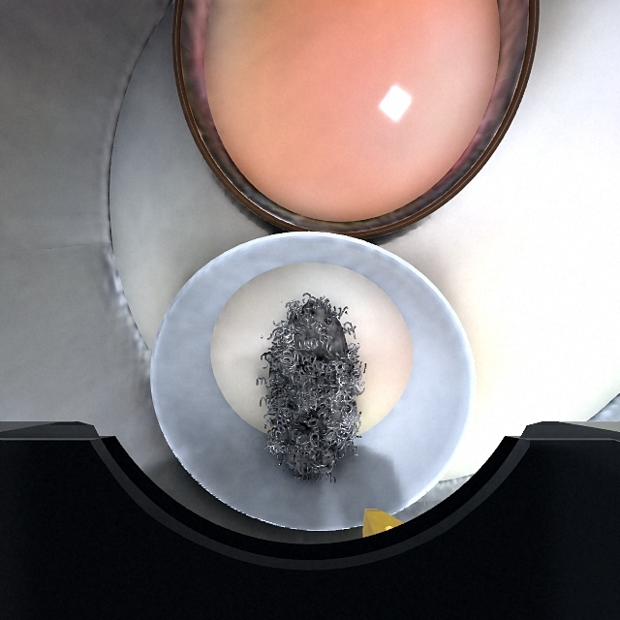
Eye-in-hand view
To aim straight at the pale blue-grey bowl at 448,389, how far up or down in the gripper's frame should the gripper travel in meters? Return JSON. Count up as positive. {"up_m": 0.006}
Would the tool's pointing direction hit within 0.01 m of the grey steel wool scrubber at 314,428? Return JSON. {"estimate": false}
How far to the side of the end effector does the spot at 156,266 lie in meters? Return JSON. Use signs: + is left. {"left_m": 0.064}
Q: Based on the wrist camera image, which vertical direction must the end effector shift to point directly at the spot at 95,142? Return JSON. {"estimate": "up"}
